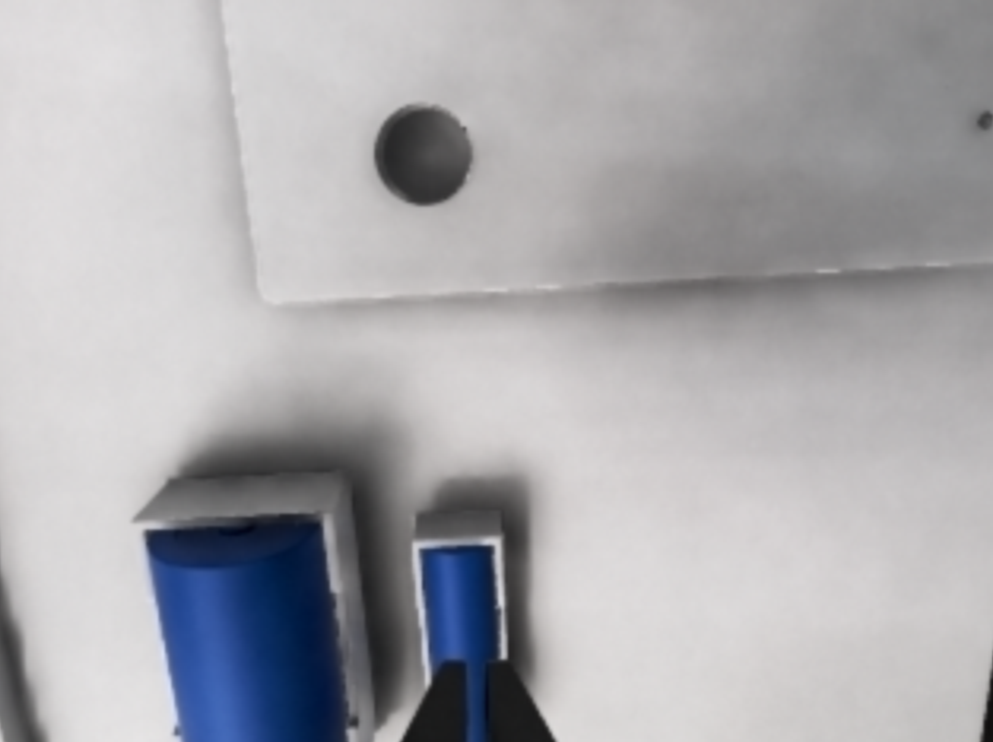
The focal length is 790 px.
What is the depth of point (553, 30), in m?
0.131
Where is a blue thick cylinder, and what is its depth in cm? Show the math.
Location: (277, 661)
Edges: (171, 686), (338, 661)
Span in the image = sqrt((338 - 171)^2 + (686 - 661)^2) = 169 px
Real span ≈ 3.1 cm
Distance from the camera = focal length * real span / span in the image = 790 * 3.1 / 169 = 14.5 cm
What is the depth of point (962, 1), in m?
0.130
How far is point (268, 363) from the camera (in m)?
0.161
